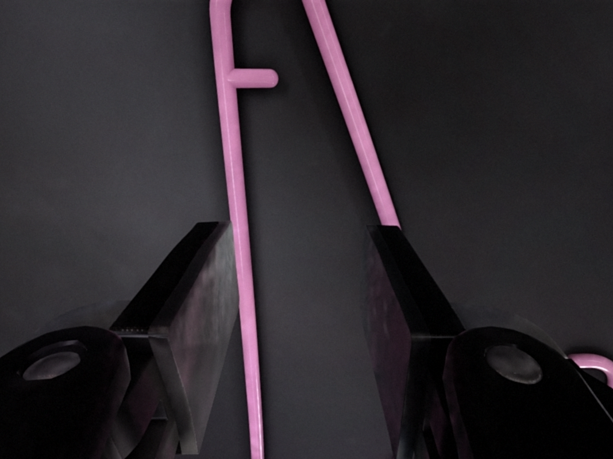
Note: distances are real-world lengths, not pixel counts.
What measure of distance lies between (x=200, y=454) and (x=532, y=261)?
0.659ft

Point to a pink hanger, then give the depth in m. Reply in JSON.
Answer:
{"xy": [262, 78], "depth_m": 0.126}

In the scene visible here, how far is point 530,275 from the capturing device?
17.2 centimetres

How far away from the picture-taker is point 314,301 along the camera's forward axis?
0.557 feet

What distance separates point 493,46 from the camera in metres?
0.134

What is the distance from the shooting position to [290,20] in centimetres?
12.7

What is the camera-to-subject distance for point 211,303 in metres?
0.058

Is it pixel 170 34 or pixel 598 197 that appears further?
pixel 598 197

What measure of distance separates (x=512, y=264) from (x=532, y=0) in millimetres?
107

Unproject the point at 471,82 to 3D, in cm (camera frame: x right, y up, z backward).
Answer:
(6.3, 5.6, -13.8)

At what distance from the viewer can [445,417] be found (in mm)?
35

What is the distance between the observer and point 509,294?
0.574 feet

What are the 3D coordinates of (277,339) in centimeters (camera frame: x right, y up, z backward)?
(-1.4, -5.4, -17.6)

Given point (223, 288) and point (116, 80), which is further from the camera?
point (116, 80)

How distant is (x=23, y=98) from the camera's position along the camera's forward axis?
0.429 ft

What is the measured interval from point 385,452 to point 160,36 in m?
0.235

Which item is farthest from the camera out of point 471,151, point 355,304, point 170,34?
point 355,304
